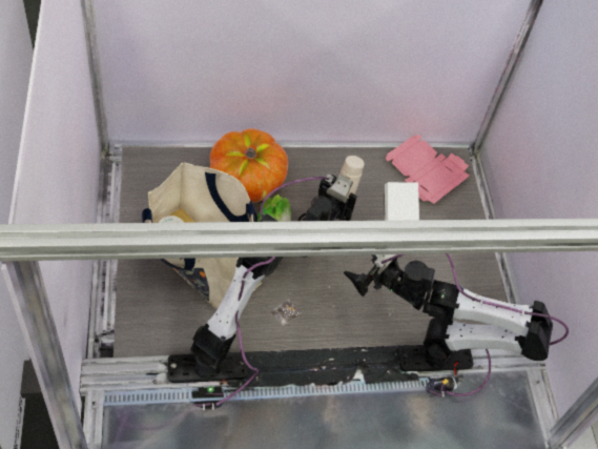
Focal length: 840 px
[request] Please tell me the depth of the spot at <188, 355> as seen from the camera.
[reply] 2.21 metres
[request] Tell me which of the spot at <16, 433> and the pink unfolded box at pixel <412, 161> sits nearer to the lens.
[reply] The spot at <16, 433>
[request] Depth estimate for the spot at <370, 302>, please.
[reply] 2.38 metres
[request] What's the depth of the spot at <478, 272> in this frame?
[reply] 2.48 metres
